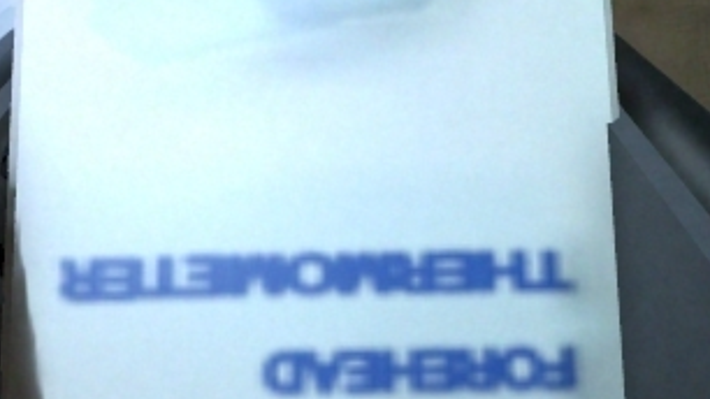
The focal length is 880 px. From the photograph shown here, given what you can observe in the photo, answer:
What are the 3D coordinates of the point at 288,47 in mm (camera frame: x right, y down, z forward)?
(-5, -11, 65)

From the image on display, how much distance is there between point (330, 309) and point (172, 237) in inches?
0.49

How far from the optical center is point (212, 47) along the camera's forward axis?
0.065 metres

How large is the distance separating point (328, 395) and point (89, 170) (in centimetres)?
2.4

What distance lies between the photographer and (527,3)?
6.6 centimetres

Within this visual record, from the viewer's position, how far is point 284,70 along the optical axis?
65 millimetres

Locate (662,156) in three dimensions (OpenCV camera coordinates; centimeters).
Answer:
(2.1, -0.3, 6.1)

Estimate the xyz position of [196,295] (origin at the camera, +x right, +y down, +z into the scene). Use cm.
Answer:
(-1.1, 0.7, 6.3)

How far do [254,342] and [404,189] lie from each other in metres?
0.015

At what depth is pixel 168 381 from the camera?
0.062 m

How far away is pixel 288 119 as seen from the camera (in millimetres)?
65

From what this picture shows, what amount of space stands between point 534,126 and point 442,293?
0.046 feet

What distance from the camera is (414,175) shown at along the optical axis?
6.4 cm

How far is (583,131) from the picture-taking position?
6.5cm

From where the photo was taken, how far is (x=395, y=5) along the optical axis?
0.216 ft

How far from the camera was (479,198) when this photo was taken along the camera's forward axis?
64mm
